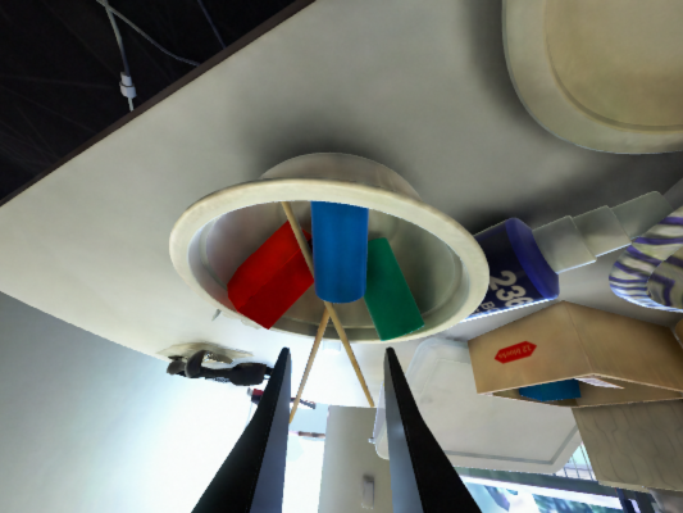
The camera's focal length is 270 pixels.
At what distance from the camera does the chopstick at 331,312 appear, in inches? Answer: ~6.9 inches
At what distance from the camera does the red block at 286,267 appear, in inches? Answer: ~6.0 inches
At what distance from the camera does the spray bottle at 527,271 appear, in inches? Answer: ~5.3 inches
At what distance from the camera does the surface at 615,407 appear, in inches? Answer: ~11.6 inches
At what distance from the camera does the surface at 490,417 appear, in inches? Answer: ~15.3 inches
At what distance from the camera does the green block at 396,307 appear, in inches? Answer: ~6.1 inches
